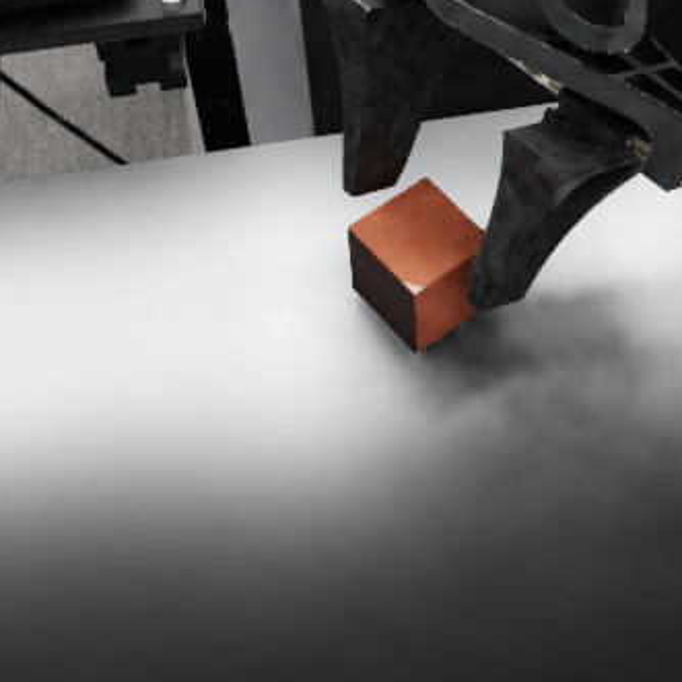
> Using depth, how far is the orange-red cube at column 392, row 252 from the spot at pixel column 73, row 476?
The straight-line distance between the orange-red cube at column 392, row 252 and the spot at pixel column 73, row 476 is 4.8in.
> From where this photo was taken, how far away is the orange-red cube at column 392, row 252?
The z-distance from the camera to the orange-red cube at column 392, row 252 is 17.4in.
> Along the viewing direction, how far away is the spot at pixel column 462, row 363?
The spot at pixel column 462, row 363 appears at a camera distance of 18.0in.
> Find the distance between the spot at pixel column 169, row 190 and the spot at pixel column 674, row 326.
The 3D distance between the spot at pixel column 169, row 190 and the spot at pixel column 674, row 326 comes to 7.2in.
